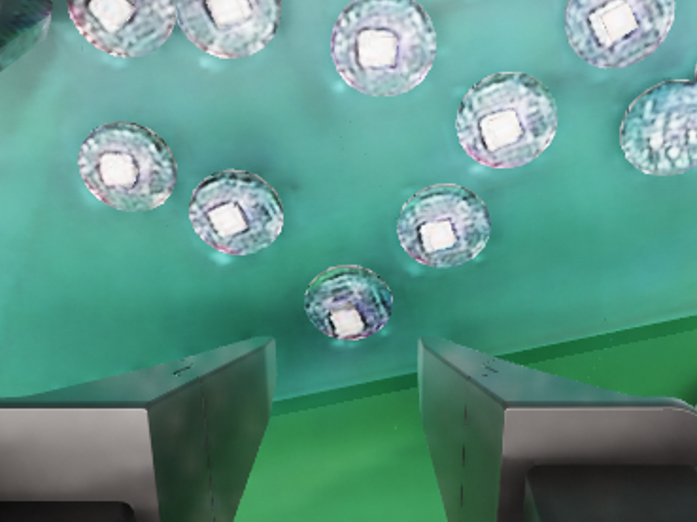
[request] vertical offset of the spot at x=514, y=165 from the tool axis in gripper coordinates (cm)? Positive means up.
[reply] 4.2
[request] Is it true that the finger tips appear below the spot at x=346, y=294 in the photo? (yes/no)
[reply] Yes.
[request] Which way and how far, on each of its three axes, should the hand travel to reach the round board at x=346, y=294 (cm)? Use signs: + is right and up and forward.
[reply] [0.0, 0.9, 1.2]
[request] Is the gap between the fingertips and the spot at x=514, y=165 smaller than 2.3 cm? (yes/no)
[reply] No.
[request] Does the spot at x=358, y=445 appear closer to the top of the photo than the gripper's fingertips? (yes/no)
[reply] No.
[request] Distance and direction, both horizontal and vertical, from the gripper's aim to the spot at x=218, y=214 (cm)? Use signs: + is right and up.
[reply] [-2.9, 3.1]
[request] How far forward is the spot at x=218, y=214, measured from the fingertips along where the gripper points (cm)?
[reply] 0.6
